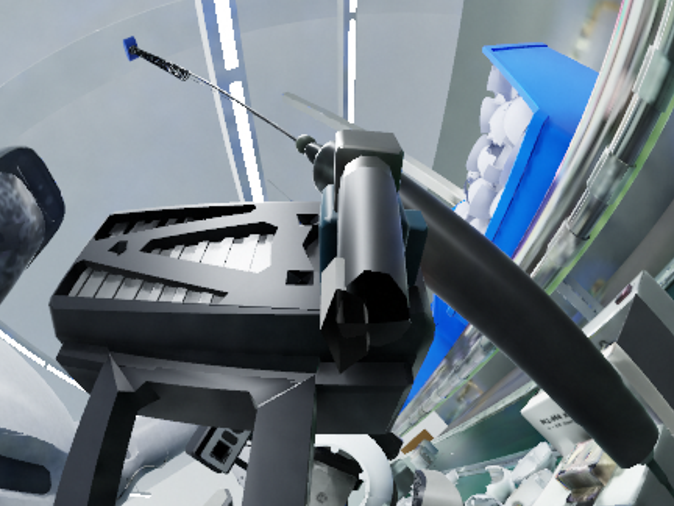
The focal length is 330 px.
The lateral correction needed for pixel <601, 208> is to the right.
From the fingertips, the distance to pixel <612, 316> comes to 25.3 centimeters.
Measured from the fingertips, pixel <345, 477> is 7.3 centimeters away.
Along the tool axis, pixel <601, 208> sits beyond the tool tip by 3.2 centimeters.
